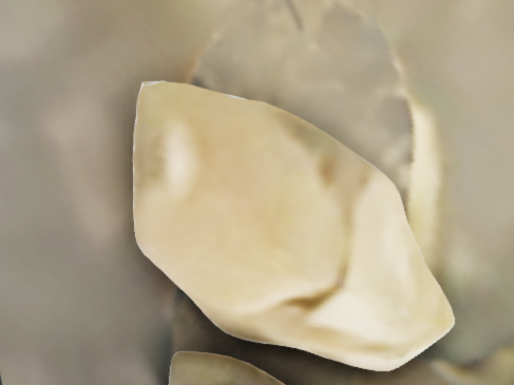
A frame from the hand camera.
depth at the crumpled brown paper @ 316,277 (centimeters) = 16.6
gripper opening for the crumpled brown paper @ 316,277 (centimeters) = 6.1
